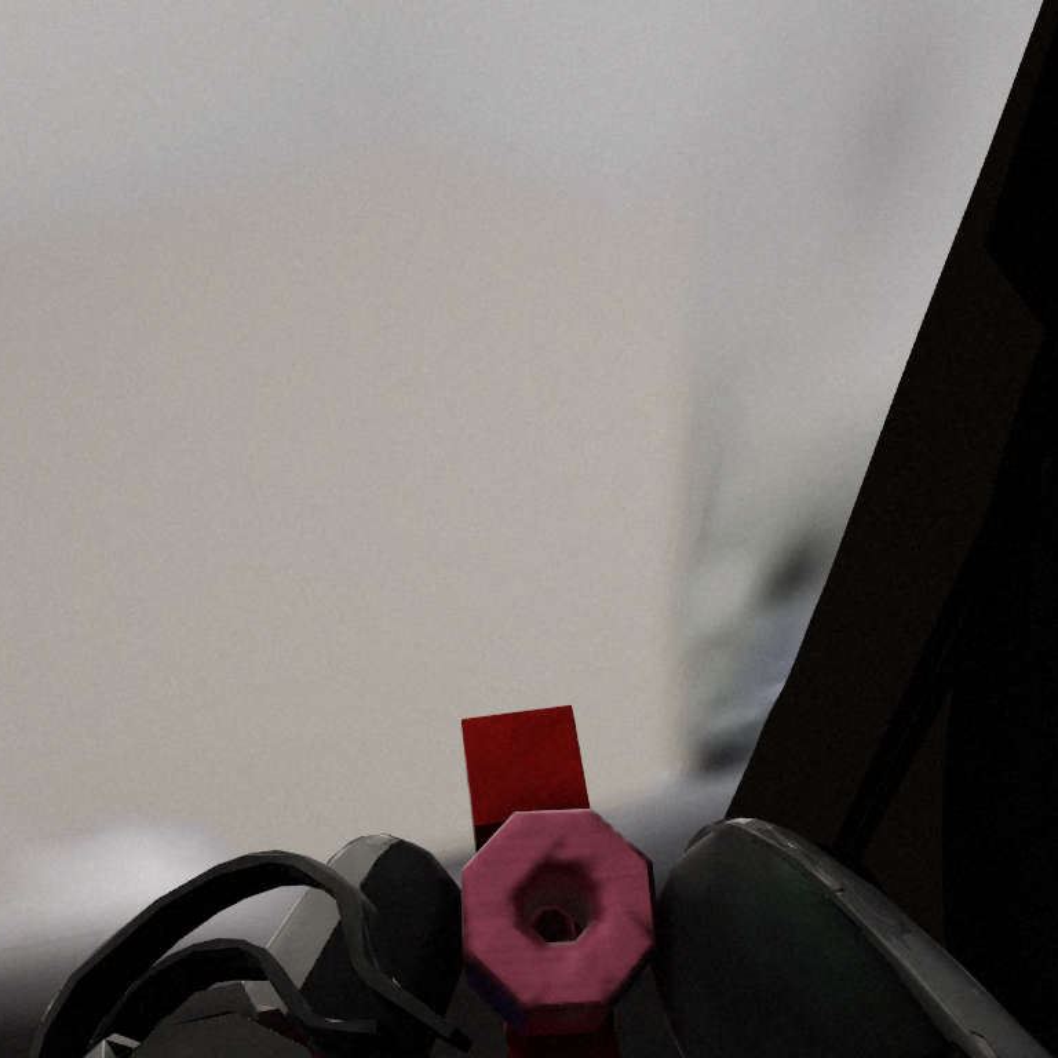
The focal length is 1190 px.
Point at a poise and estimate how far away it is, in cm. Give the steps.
Location: (623, 930)
Edge pixels: (554, 810), (566, 1033)
Apparent size = sqrt((566 - 554)**2 + (1033 - 810)**2) = 223 px
Actual size ~ 2.7 cm
Depth = focal length * actual size / apparent size = 1190 * 2.7 / 223 = 14.4 cm
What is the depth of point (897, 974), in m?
0.119
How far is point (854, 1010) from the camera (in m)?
0.116
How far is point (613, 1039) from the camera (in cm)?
15.2
